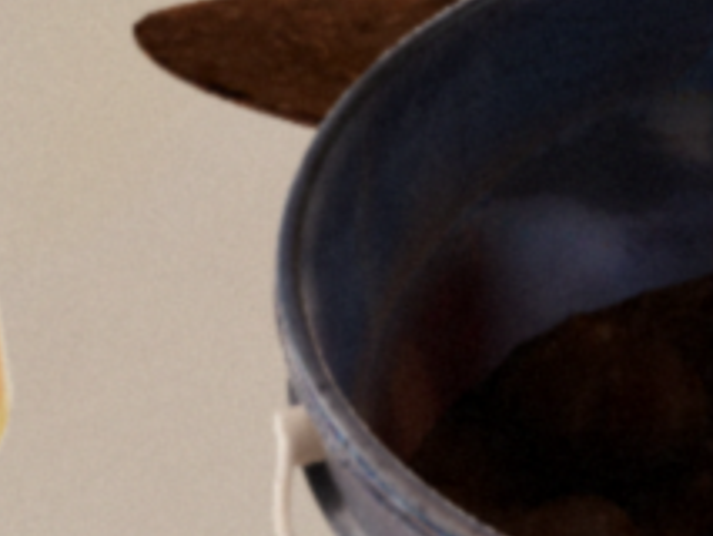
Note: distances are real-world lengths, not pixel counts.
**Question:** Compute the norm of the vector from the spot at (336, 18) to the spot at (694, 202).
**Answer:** The spot at (336, 18) and the spot at (694, 202) sit about 0.225 metres from each other.

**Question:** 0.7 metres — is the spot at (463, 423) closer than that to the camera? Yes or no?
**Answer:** yes

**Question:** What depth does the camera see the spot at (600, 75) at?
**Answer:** The camera is separated from the spot at (600, 75) by 0.514 metres.

